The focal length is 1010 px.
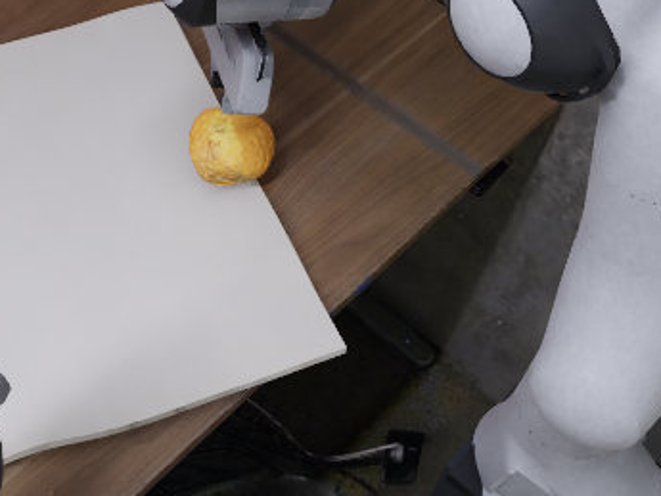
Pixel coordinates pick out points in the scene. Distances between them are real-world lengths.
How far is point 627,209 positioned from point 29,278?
76.1cm

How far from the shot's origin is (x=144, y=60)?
1.403 metres

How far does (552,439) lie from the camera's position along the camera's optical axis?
972 millimetres

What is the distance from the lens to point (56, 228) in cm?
124.3

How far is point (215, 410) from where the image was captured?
114.6 cm

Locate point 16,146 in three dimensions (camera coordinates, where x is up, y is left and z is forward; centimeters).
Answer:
(13.3, 41.2, 130.5)

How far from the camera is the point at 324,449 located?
204.9 centimetres

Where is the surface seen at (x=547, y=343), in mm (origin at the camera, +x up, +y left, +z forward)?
(-76, -171, 806)

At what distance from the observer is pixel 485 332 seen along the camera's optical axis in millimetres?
2000

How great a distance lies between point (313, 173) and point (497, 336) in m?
0.778

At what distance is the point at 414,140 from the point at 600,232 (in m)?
0.666

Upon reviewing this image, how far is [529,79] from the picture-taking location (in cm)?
62.2

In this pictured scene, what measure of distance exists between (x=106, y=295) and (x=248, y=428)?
3.017ft

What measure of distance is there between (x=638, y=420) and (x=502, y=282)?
3.591 feet

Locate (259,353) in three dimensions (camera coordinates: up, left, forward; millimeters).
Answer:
(-123, 83, 1171)

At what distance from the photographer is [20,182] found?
50.20 inches

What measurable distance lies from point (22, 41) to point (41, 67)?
2.30 inches

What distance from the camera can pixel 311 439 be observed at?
6.749 feet
